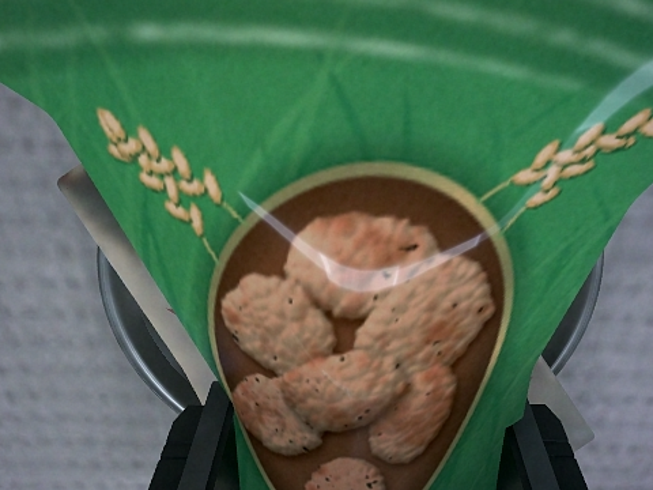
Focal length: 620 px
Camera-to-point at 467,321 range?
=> ~99 millimetres.
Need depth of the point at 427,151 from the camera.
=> ~87 millimetres.
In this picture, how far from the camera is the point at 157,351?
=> ~194 millimetres.
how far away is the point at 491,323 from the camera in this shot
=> ~102 millimetres.
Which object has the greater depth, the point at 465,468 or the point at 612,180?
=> The point at 465,468.
